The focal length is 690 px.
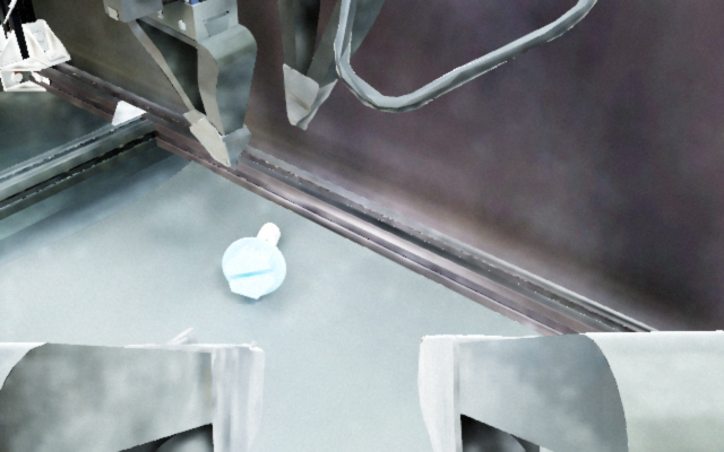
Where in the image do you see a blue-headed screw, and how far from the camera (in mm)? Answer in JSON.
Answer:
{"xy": [246, 271], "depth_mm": 359}

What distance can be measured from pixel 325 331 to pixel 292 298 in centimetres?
3.1

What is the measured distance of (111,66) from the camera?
1.784ft

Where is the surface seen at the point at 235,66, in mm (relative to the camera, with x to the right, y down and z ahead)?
(-46, -58, 250)

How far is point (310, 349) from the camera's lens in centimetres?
34.7

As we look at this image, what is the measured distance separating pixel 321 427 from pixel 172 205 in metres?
0.198

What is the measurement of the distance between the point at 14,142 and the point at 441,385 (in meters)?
0.483

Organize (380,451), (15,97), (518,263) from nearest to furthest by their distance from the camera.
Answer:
(380,451), (518,263), (15,97)

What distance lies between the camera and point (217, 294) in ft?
1.237

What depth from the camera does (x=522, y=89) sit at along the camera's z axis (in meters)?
0.332

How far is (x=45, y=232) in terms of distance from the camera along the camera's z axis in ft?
1.368

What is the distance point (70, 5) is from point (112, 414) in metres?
0.543

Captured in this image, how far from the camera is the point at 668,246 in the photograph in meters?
0.324

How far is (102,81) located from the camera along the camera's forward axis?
54.2 centimetres

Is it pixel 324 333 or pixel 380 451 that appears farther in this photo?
pixel 324 333

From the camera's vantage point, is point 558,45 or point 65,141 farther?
point 65,141

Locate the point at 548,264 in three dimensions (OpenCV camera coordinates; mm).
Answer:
(101, 21, 376)

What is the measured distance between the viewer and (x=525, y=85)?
0.330 meters
